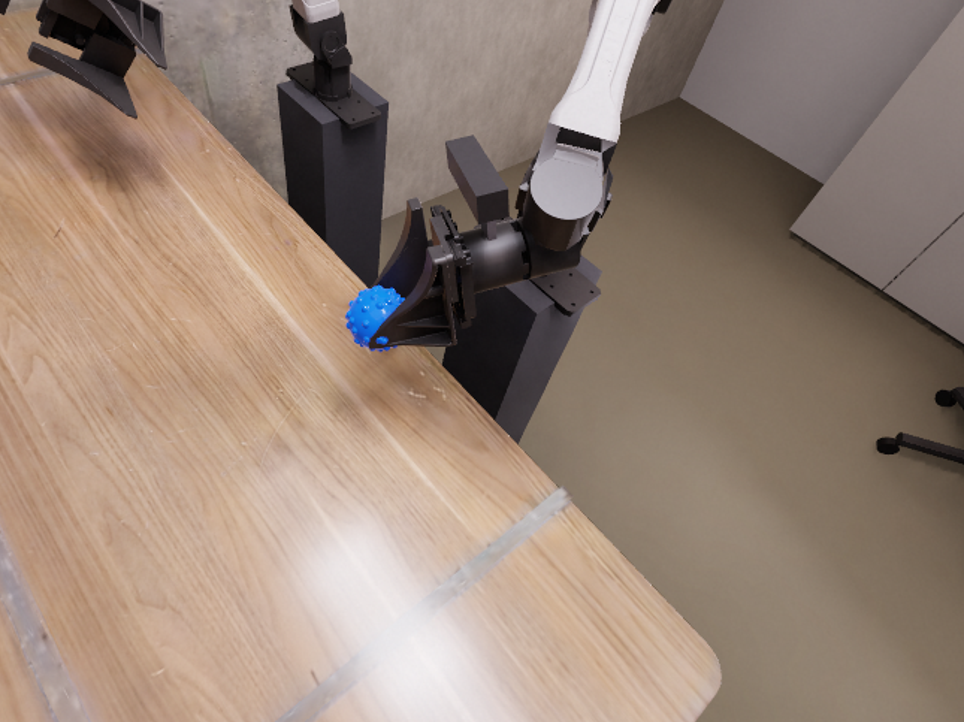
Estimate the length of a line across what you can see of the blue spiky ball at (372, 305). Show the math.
Real size ≈ 5.3 cm
Opposite edges: (351, 334), (386, 288)
Apparent size = sqrt((386 - 351)^2 + (334 - 288)^2) = 58 px
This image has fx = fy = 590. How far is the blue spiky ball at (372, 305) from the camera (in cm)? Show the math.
Depth = focal length * real size / apparent size = 590 * 5.3 / 58 = 53.9 cm
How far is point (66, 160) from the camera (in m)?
0.85
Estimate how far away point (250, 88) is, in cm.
147.9
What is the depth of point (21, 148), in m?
0.85
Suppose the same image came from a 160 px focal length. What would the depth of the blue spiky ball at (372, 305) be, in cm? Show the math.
Depth = focal length * real size / apparent size = 160 * 5.3 / 58 = 14.6 cm
